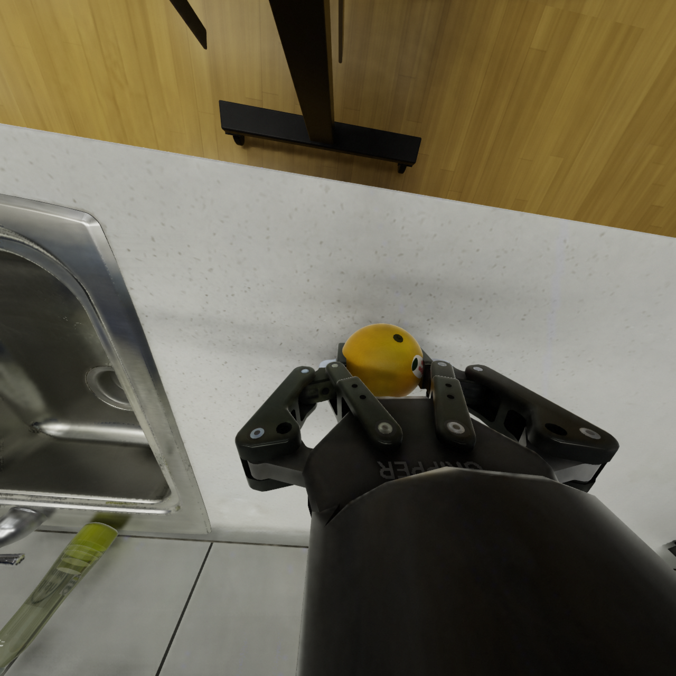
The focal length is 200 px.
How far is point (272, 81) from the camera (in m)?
0.682
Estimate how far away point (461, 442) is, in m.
0.067
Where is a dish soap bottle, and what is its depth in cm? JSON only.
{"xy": [54, 592], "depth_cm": 30.0}
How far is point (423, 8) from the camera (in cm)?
61.0
